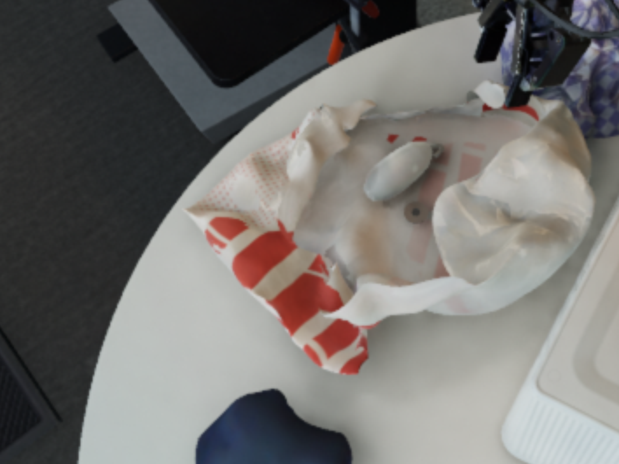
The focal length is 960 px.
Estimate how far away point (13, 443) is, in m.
1.676
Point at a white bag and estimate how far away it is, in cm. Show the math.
Pixel: (345, 240)
Opposite edges: (268, 309), (559, 101)
Size in the image = √((559 − 268)² + (309 − 101)²) = 358 px
True size ≈ 34.4 cm
Distance from the camera = focal length × true size ÷ size in the image = 960 × 34.4 ÷ 358 = 92.2 cm
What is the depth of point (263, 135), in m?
1.057
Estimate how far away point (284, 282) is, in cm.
92.7
